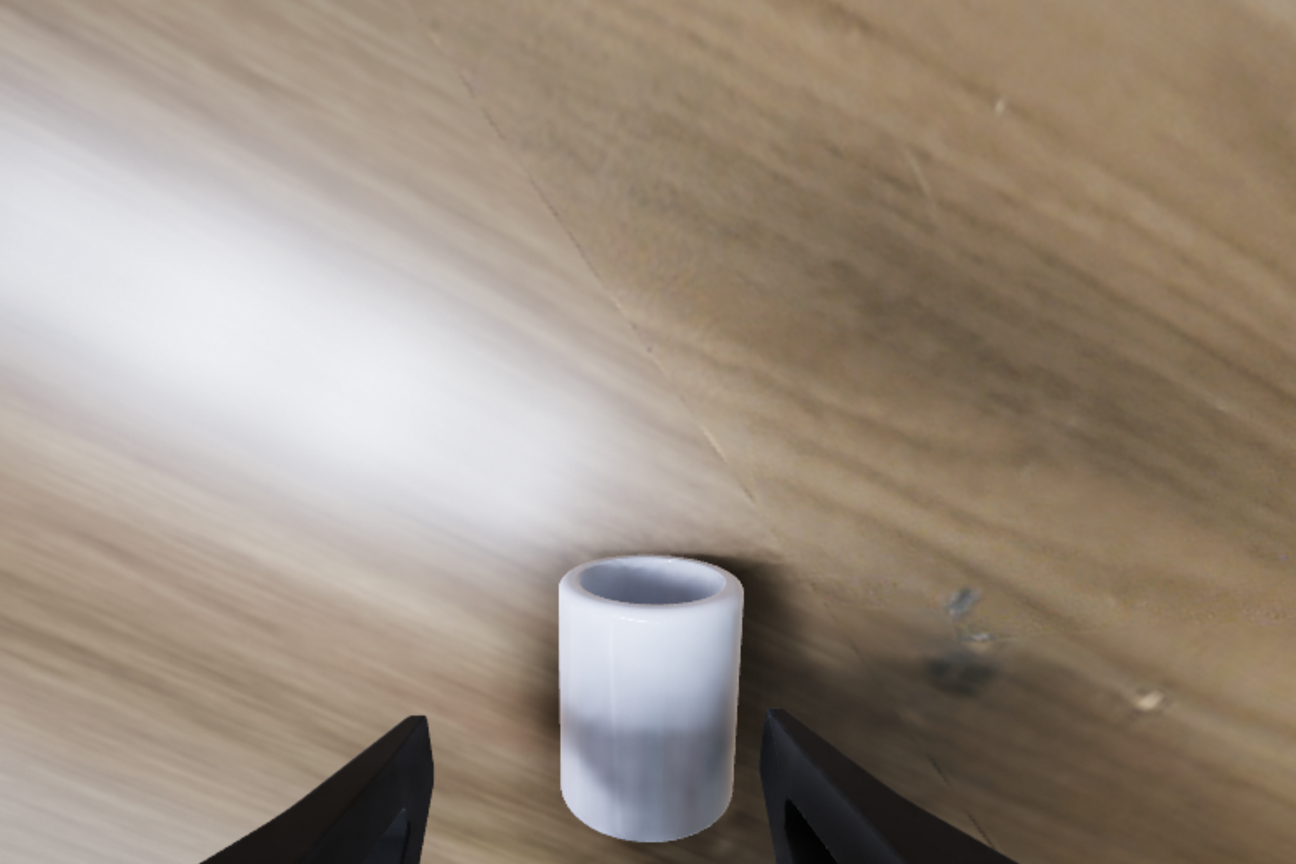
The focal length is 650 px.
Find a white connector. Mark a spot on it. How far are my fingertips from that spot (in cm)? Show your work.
Where the fingertips would meet: pixel (598, 741), depth ≈ 11.3 cm
White connector: pixel (619, 664), depth ≈ 10.4 cm
Ahead = object depth - fingertip depth = 10.4 - 11.3 = -0.9 cm
Right of the fingertips ≈ 0.4 cm
Down from the fingertips ≈ -1.5 cm
Distance = √(ahead² + right² + down²) = √((-0.9)² + 0.4² + (-1.5)²) = 1.8 cm
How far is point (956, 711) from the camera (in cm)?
14.4
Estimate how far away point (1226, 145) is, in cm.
12.0
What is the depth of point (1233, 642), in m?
0.142
